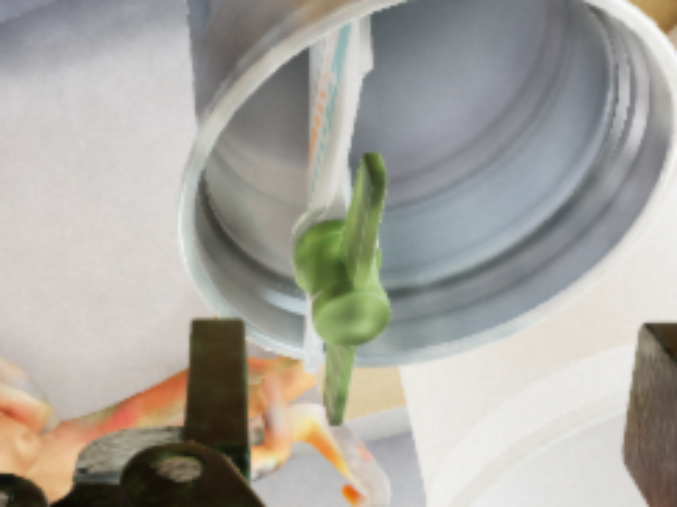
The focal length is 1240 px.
Comparing pixel (296,210) and pixel (402,424), the more distant object is pixel (402,424).
The camera is separated from pixel (68,318) by 45 in.
In this image, the depth of pixel (302,29) is roughly 8 in.
When pixel (299,377) and pixel (436,243) are compared by distance to the camera, the closer is pixel (436,243).
Looking through the camera, pixel (597,43) is about 10 in away.
The direct distance between pixel (597,43) and pixel (436,243) works out to 2 in.
The vector from pixel (68,318) to pixel (302,29) has a length of 39 in.
